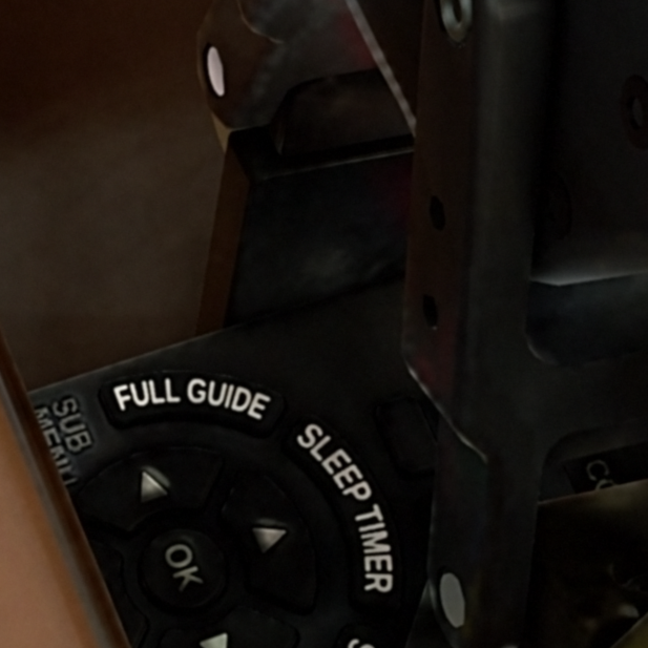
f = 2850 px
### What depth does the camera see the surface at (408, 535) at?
The depth is 28.3 centimeters.

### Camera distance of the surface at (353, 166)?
About 28.1 centimeters.

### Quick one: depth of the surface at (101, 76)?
Maybe 36.4 centimeters.

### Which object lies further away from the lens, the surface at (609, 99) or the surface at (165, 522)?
Looks like the surface at (165, 522).

